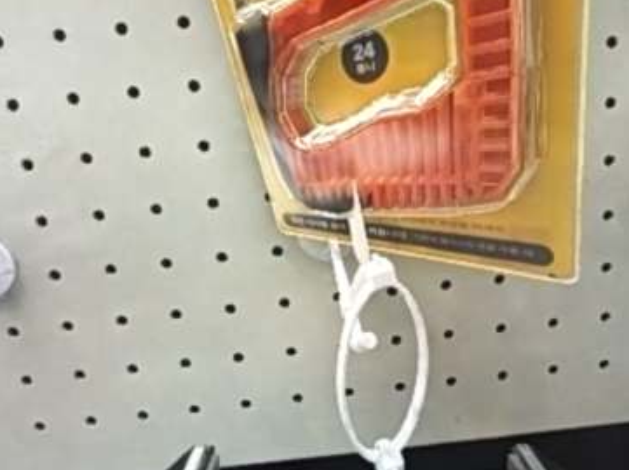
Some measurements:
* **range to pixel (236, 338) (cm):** 20.5
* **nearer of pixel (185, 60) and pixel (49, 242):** pixel (185, 60)
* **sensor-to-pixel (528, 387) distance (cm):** 21.1
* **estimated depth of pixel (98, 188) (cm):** 18.0
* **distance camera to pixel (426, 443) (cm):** 22.5
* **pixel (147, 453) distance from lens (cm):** 23.1
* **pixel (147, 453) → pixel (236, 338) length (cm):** 8.9
